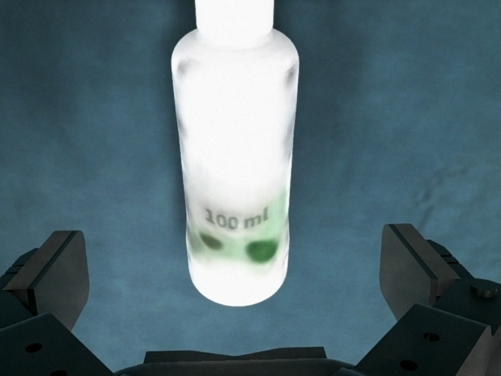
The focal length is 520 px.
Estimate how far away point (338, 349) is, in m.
0.272
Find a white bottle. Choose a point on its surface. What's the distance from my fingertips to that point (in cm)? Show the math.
Where the fingertips would meet: at (235, 249), depth ≈ 15.5 cm
White bottle: at (242, 168), depth ≈ 15.1 cm
Ahead = object depth - fingertip depth = 15.1 - 15.5 = -0.4 cm
Right of the fingertips ≈ 0.2 cm
Down from the fingertips ≈ -2.4 cm
Straight-line distance = √(ahead² + right² + down²) = √((-0.4)² + 0.2² + (-2.4)²) = 2.4 cm
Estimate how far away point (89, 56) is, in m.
0.169
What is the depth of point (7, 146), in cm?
18.9
